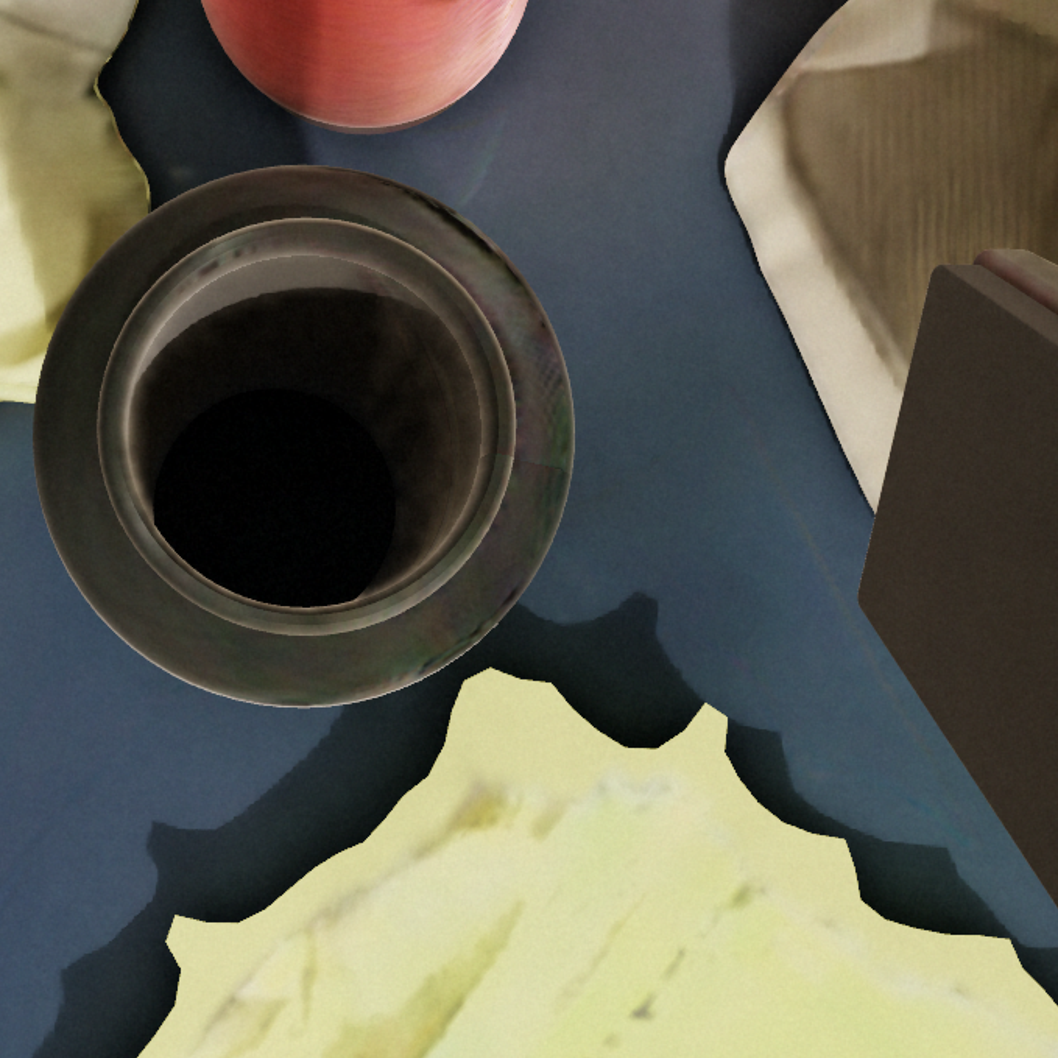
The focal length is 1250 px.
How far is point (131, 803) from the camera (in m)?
0.22
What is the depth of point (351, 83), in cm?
19.5
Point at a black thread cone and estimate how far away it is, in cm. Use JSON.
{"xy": [407, 273], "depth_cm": 10.3}
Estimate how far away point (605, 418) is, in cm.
22.2
